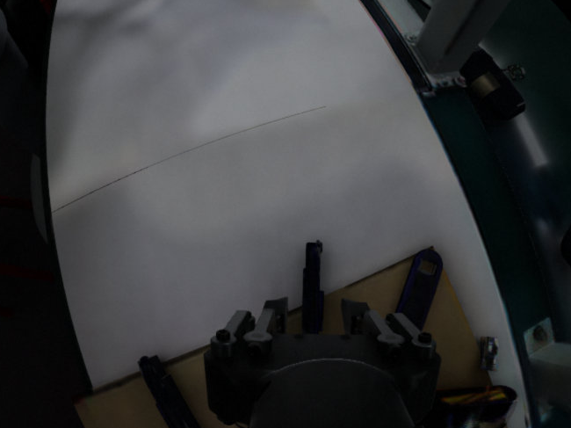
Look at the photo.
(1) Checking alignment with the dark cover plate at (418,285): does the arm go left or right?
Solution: Should be right.
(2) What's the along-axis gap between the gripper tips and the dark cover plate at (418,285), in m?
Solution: That'd be 0.023 m.
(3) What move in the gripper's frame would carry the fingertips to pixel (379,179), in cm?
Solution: You'd move 5.9 cm to the right, 9.1 cm up and 5.6 cm forward.
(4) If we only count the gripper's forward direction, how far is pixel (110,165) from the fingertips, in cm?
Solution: That'd be 5.9 cm.
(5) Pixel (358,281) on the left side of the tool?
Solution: No
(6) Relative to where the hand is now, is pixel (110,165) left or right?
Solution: Left, as far as I can tell.
